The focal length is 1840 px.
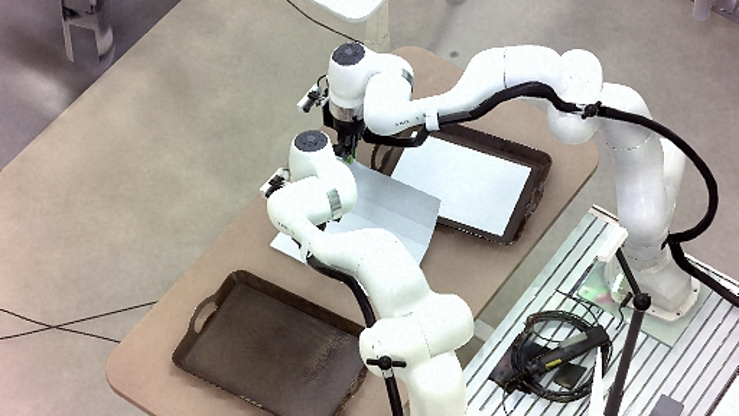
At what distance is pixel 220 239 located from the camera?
4214 millimetres

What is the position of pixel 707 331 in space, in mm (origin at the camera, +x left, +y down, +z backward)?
(-780, 284, -4245)

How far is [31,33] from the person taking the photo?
5.81 metres

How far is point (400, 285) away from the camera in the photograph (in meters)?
3.41

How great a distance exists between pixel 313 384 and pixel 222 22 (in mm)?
2123

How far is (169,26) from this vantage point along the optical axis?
5829mm

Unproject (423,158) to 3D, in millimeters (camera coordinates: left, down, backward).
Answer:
(-128, -117, -4346)

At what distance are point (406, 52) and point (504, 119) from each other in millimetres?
313

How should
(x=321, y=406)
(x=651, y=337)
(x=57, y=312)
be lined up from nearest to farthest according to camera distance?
(x=321, y=406) < (x=651, y=337) < (x=57, y=312)

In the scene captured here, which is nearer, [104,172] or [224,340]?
[224,340]

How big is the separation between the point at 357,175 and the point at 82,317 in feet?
4.33

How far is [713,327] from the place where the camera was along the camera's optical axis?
4.25 meters

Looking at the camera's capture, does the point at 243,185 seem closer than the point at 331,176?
No

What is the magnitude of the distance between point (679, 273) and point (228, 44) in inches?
80.77

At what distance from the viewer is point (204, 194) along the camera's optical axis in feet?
17.82

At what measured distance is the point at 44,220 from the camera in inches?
211.56

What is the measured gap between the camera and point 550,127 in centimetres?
380.9
